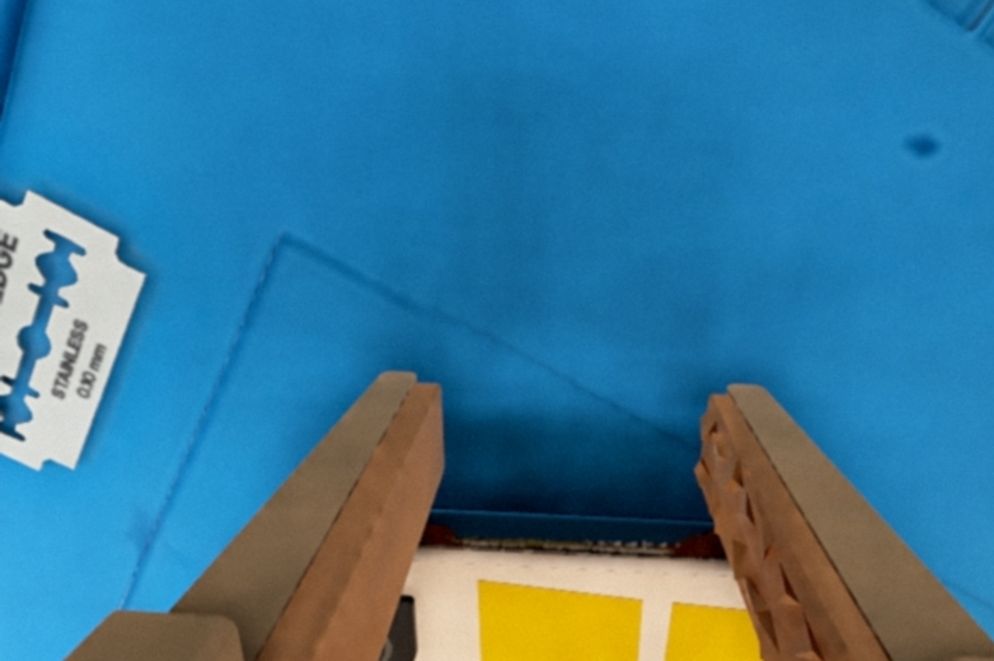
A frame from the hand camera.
By how much should the gripper move forward to bring its tips level with the razor blade? Use inches.
0.4
Does the end effector have to travel left to line up with the razor blade? (Y/N)
Y
